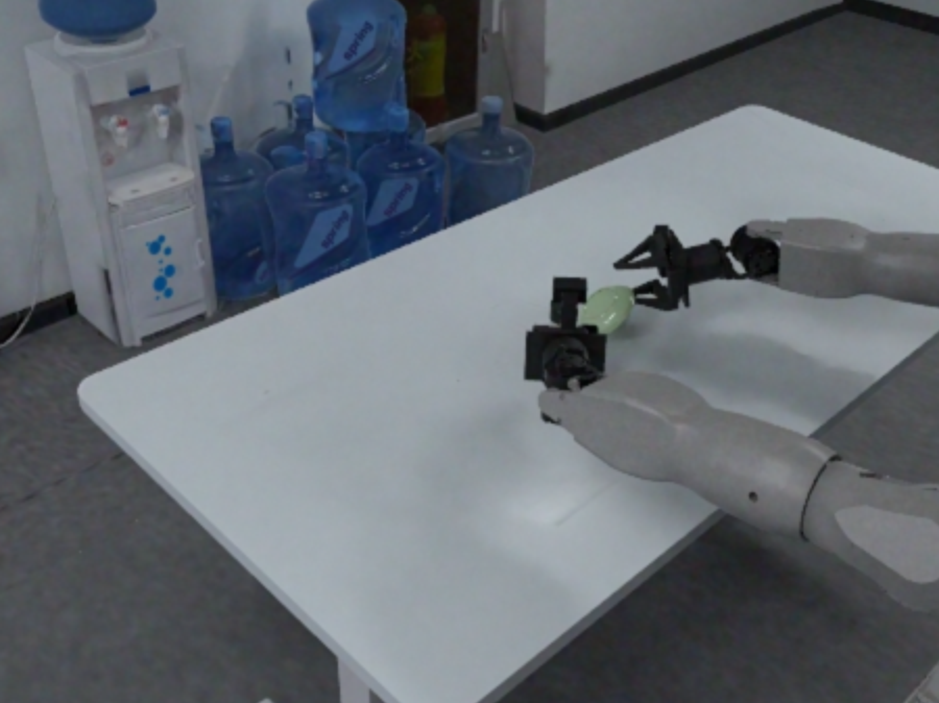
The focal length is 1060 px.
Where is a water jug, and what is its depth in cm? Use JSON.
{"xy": [347, 26], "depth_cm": 292.0}
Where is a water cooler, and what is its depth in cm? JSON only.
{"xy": [151, 155], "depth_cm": 277.8}
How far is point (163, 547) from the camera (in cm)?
228.1
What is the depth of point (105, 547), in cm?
227.2
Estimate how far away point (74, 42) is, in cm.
254.7
